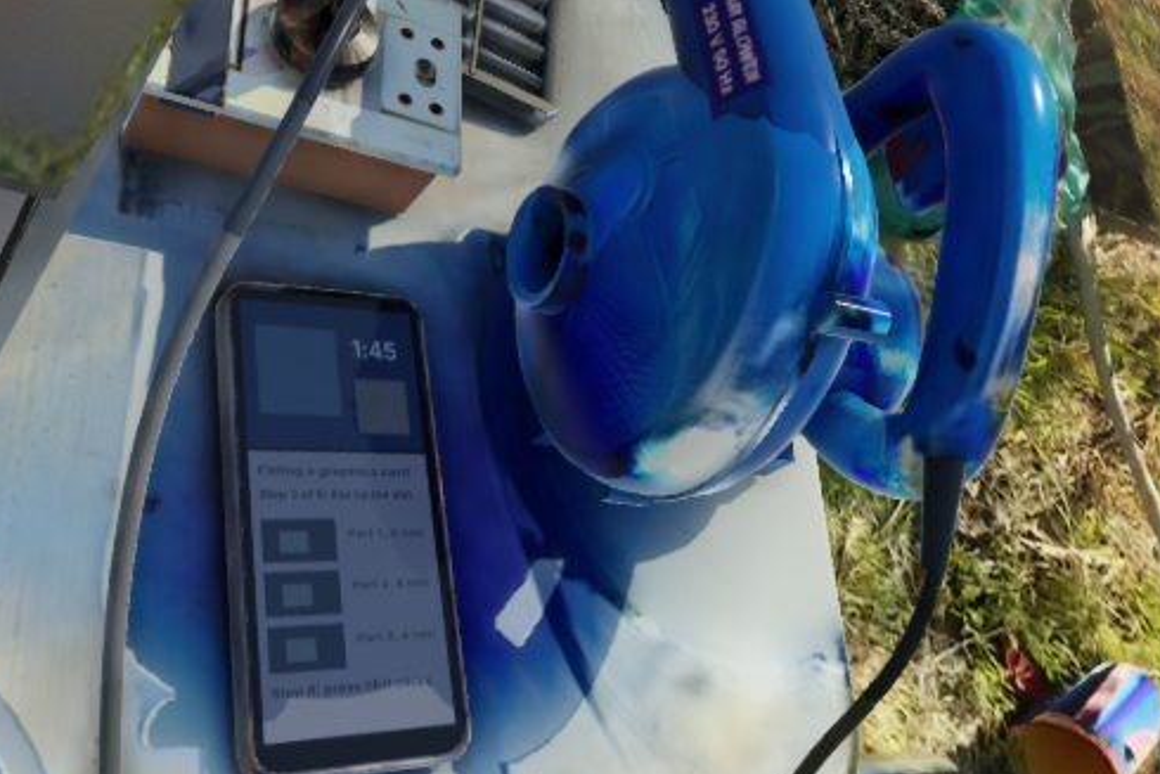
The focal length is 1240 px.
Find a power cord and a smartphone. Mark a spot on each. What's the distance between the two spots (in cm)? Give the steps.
Power cord: pixel (304, 24), depth ≈ 40.9 cm
Smartphone: pixel (394, 668), depth ≈ 38.9 cm
Difference across the image ≈ 21.0 cm
Depth difference = 40.9 - 38.9 = 2.0 cm
Straight-line distance = sqrt(difference across the image^2 + depth difference^2) = sqrt(21.0^2 + 2.0^2) = 21.1 cm
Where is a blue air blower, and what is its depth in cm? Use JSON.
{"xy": [704, 339], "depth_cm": 36.4}
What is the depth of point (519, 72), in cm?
52.3
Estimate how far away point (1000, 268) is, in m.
0.388
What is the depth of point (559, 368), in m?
0.408
